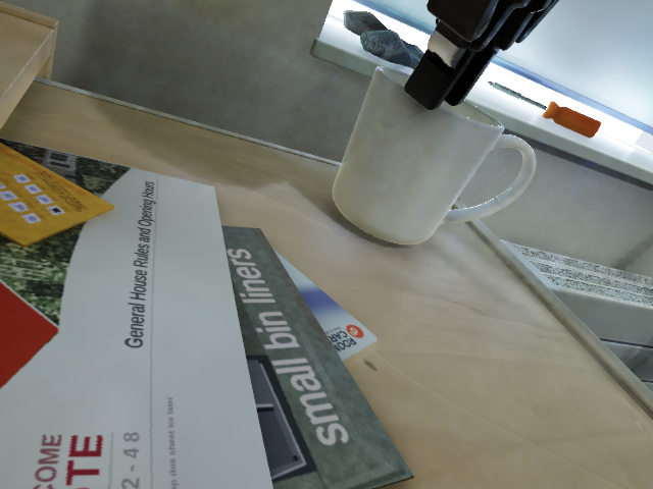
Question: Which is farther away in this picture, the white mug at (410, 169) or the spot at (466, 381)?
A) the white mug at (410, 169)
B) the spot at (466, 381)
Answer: A)

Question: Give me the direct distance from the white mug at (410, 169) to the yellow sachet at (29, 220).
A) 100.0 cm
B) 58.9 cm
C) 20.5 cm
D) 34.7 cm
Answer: C)

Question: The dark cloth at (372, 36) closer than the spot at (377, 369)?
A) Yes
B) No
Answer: B)

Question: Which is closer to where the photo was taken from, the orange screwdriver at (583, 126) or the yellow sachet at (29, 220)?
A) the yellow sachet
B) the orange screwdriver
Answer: A)

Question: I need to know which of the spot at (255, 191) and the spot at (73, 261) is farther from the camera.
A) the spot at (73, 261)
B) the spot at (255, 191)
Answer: B)

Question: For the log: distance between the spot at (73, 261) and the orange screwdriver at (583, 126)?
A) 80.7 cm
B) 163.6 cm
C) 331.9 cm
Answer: A)

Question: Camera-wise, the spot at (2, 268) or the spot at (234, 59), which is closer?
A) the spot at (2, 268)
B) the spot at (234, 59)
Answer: A)

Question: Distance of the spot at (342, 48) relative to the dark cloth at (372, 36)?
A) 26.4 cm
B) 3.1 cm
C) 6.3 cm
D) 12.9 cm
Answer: C)

